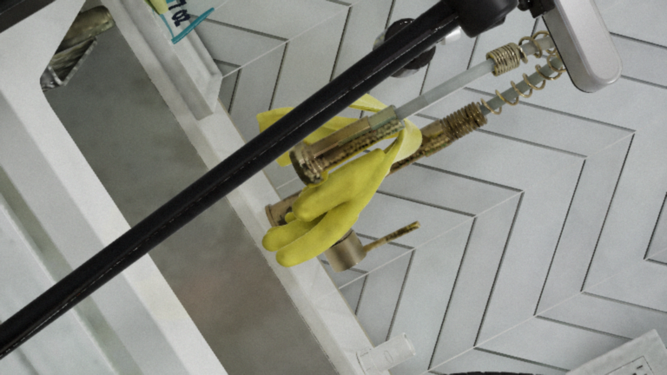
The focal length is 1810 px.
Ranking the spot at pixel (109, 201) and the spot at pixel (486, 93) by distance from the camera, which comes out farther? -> the spot at pixel (486, 93)
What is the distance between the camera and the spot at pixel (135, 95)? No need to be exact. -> around 2.0 m
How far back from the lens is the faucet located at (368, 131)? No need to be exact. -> around 1.8 m
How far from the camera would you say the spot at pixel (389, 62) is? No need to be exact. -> around 1.1 m
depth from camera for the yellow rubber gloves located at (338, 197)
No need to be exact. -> around 1.9 m
